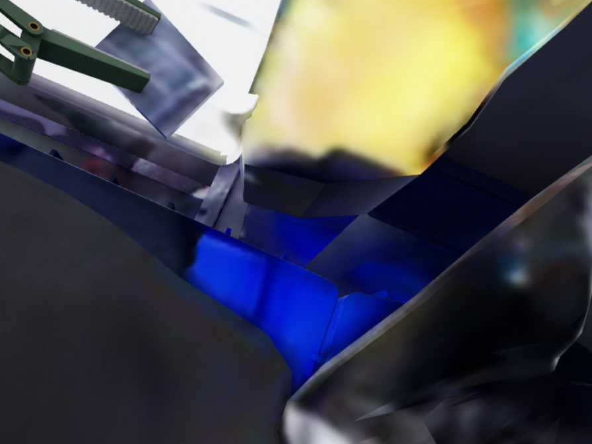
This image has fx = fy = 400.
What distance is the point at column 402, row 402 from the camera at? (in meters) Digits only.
0.423

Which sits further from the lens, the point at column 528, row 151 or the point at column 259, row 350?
point at column 528, row 151

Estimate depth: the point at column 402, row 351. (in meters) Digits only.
0.444

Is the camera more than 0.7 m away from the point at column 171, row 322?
No.

